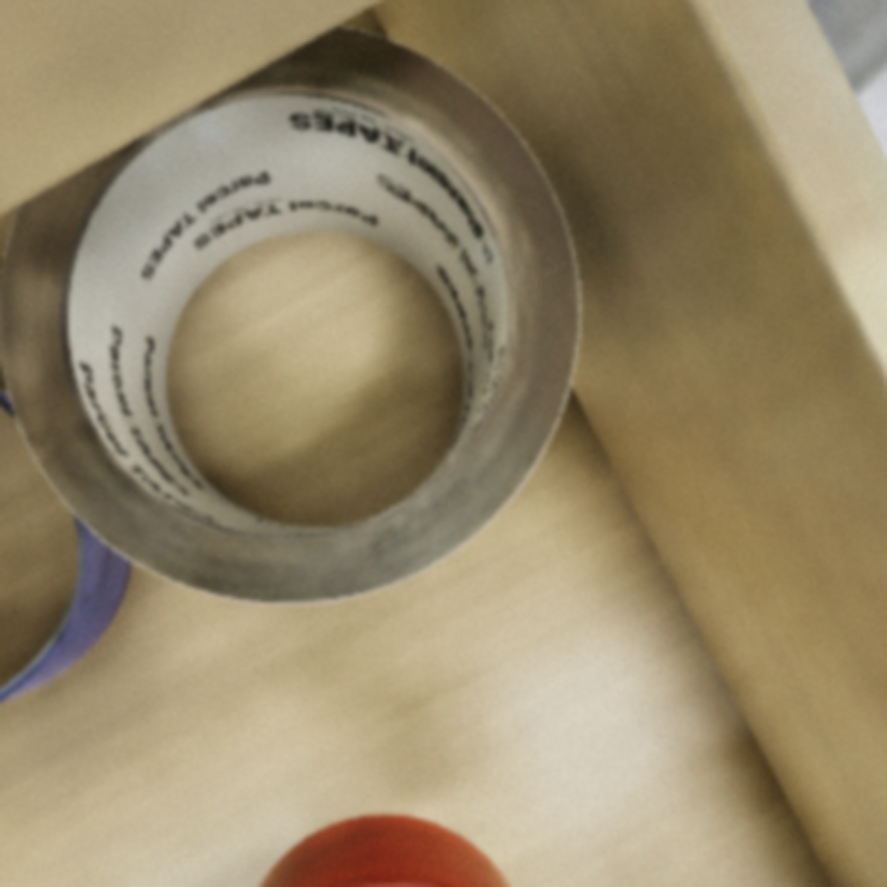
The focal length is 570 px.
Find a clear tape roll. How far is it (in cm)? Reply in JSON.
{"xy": [123, 235], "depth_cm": 11.1}
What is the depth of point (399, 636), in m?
0.150
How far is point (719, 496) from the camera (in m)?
0.110
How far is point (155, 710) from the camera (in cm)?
15.1
